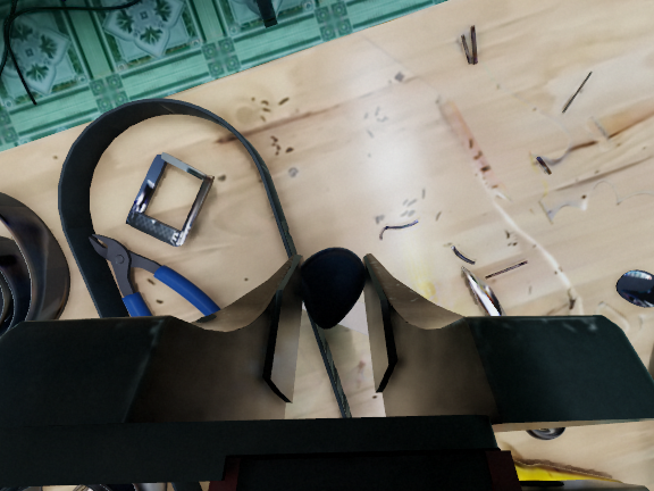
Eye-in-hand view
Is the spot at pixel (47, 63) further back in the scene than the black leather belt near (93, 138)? Yep.
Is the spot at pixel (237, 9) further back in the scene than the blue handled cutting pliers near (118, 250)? Yep.
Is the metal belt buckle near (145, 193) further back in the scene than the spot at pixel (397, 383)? Yep.
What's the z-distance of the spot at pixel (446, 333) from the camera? Estimated at 0.044 metres.
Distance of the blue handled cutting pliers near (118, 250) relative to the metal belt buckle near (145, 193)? roughly 0.046 metres
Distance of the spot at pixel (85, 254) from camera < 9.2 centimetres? Nope.
